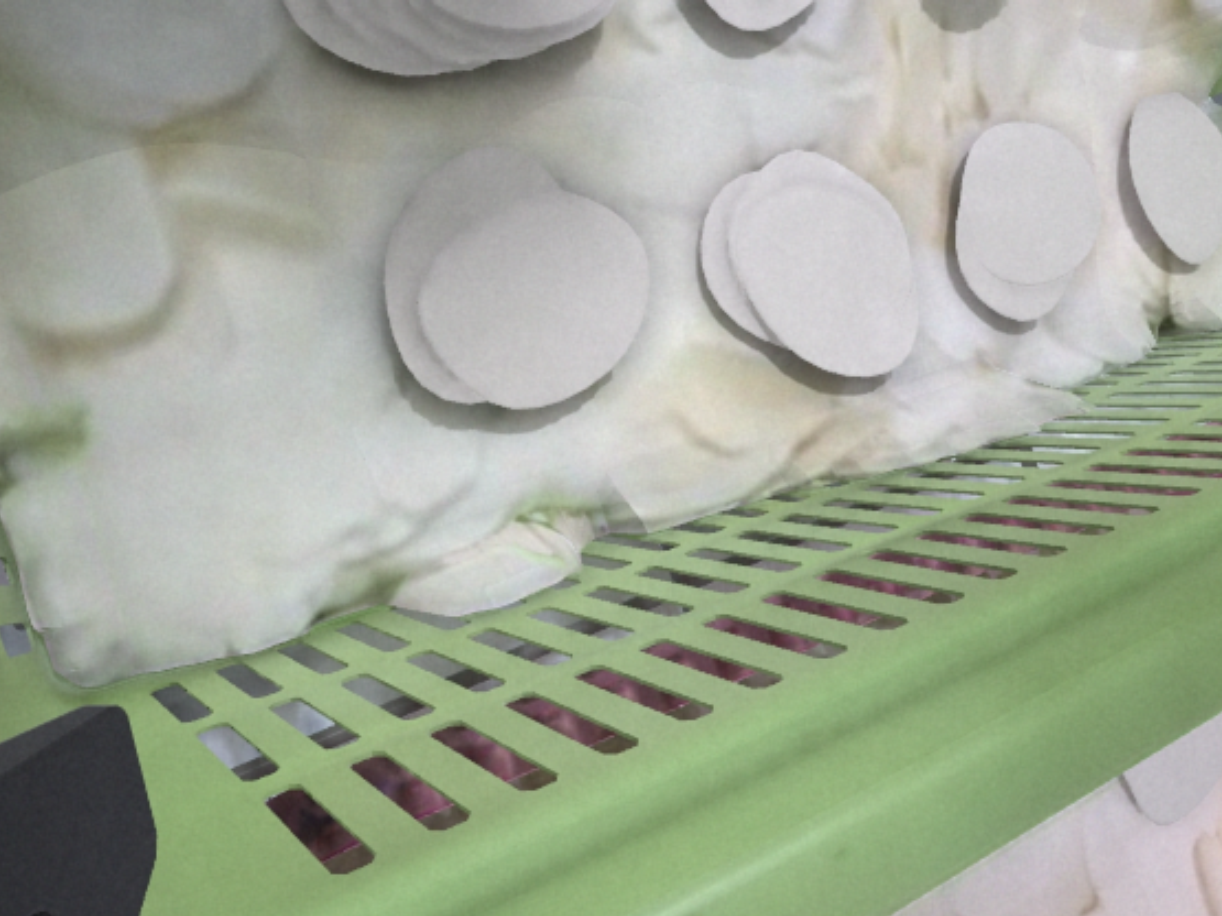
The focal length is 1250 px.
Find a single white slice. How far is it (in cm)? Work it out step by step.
Location: (1170, 170)
Opposite edges: (1170, 92), (1195, 263)
Size in pixels = √((1195 − 1170)² + (263 − 92)²) = 173 px
True size ≈ 6.4 cm
Depth = focal length × true size / size in pixels = 1250 × 6.4 / 173 = 46.2 cm
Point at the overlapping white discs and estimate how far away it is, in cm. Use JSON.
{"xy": [776, 241], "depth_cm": 35.4}
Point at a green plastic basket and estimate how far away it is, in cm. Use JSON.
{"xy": [776, 820], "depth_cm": 17.5}
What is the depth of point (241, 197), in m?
0.29
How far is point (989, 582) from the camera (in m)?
0.24
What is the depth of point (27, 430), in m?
0.28
